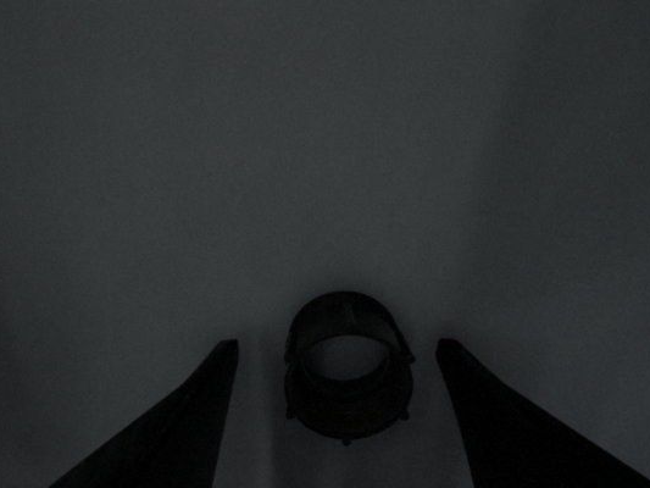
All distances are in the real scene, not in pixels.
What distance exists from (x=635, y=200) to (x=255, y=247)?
175mm

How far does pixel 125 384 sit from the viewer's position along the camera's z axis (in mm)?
137

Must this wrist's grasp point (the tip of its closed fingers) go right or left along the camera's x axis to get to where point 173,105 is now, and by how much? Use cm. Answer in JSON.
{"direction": "left", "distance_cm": 7.0}

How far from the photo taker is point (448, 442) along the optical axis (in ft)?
0.48

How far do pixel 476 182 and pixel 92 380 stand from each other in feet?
0.73

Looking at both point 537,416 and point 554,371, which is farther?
point 554,371

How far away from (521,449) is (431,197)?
3.51 inches

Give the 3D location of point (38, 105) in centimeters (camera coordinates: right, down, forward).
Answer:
(-12.1, -5.9, 10.4)

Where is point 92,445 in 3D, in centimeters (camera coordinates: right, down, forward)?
(-13.8, 12.0, 14.7)

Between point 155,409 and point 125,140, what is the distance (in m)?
0.11

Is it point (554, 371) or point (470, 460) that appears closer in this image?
point (470, 460)

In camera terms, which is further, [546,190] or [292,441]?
[292,441]

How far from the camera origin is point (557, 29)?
98 millimetres

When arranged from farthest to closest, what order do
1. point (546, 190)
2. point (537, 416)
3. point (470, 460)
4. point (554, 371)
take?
point (554, 371) > point (546, 190) > point (470, 460) > point (537, 416)

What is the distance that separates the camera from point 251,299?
0.12 m

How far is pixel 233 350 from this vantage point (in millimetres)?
102

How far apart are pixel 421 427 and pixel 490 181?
138 millimetres

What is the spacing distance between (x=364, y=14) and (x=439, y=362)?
0.15 meters

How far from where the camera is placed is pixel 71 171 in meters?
0.11

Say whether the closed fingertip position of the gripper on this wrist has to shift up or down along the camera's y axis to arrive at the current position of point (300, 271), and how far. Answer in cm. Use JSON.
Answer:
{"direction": "up", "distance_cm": 4.1}

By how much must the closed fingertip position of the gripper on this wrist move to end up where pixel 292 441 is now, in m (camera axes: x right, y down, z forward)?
(-0.026, 0.061, 0.036)

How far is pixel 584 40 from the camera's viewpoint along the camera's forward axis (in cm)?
9.8

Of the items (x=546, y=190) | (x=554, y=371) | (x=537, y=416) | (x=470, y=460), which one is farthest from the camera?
(x=554, y=371)

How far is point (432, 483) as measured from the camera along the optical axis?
0.500ft

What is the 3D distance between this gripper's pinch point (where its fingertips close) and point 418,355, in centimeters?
4.9

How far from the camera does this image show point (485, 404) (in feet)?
0.26

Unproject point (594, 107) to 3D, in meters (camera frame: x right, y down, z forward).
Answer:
(0.113, -0.057, 0.104)
